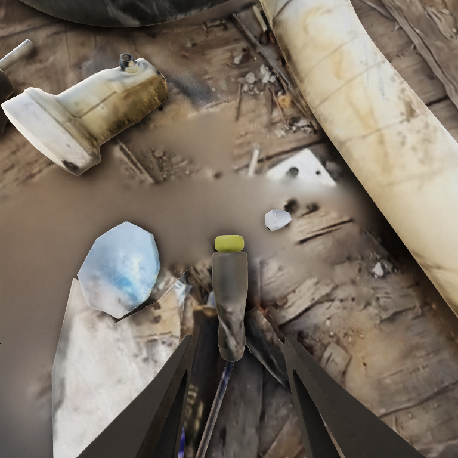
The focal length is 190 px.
Query: camera to the pale blue plastic scrap seen at (117, 278) distance pls
Answer in a sentence.
Result: That's 5.9 inches.
Query: What's the along-axis gap between the gripper tips and the spot at (378, 110)? Tell me briefly.
Result: Approximately 3.1 inches.
Query: Does the TCP fall short of the spot at (141, 198) after 2.6 inches along its heading? True or false?
Result: True
Query: Compute the up-down displacement of the pale blue plastic scrap seen at (117, 278) from the gripper's pointing axis in the end effector's frame. Answer in a sentence.
Result: You need 0.3 inches up.
